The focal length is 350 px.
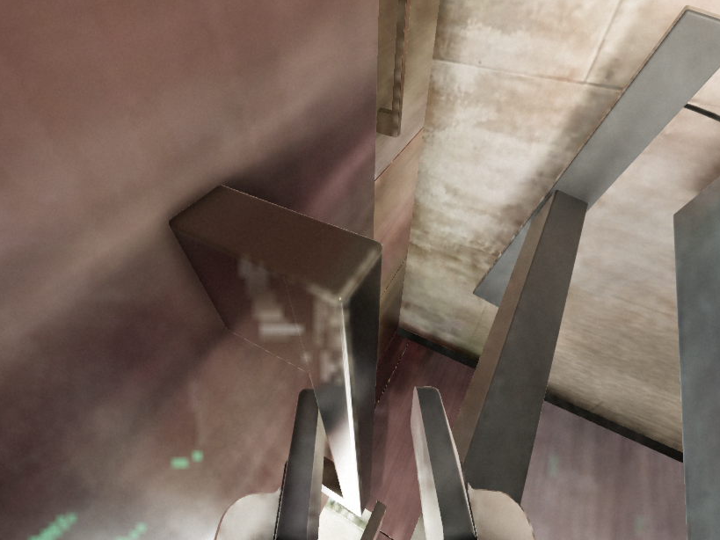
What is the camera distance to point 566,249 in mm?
541

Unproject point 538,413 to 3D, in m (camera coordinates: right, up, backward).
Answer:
(0.194, -0.157, -0.375)

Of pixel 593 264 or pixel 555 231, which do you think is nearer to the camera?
pixel 555 231

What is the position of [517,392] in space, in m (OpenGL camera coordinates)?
(0.176, -0.138, -0.386)

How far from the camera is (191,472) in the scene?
0.092 meters

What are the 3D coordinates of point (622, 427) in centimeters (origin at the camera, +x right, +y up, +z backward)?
(90.4, -54.5, -118.1)

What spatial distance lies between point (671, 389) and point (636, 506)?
34.0 cm

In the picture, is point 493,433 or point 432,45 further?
point 432,45

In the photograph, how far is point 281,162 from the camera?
0.080 m

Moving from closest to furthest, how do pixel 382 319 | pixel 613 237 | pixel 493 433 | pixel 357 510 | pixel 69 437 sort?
1. pixel 69 437
2. pixel 357 510
3. pixel 493 433
4. pixel 613 237
5. pixel 382 319

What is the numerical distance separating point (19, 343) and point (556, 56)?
793 millimetres

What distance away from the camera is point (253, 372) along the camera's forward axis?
103 millimetres

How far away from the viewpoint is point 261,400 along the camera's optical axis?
0.114 meters

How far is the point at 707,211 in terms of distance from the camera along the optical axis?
0.557 m

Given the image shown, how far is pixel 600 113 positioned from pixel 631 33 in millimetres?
124

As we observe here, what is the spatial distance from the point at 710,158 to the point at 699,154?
0.063ft

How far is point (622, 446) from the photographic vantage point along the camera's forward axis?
41.75 inches

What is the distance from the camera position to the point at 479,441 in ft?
1.145

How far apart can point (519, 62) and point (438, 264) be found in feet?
1.931

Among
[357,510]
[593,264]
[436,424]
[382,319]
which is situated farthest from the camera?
[382,319]

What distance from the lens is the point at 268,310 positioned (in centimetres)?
6.2

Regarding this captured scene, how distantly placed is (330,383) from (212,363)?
32 mm

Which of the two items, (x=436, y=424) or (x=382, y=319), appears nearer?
(x=436, y=424)
